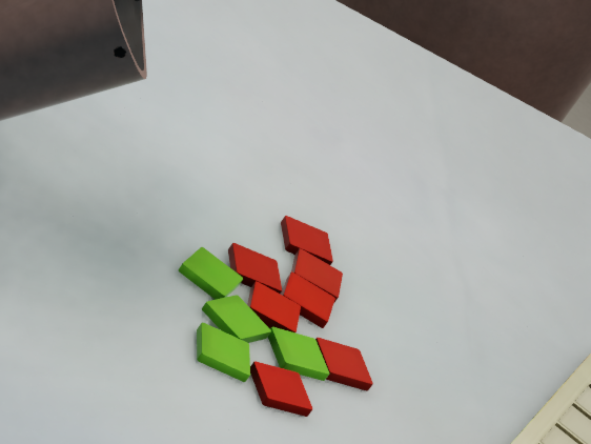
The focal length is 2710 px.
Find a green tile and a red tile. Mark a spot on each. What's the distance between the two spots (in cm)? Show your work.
Green tile: pixel (301, 349), depth: about 127.6 cm
Red tile: pixel (323, 273), depth: about 134.4 cm
Offset across the image: about 3.9 cm
Depth offset = 134.4 - 127.6 = 6.8 cm
Total distance = sqrt(offset across the image^2 + depth offset^2) = sqrt(3.9^2 + 6.8^2) = 7.8 cm
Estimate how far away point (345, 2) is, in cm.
177.0
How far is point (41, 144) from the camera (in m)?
1.308
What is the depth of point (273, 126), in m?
1.450
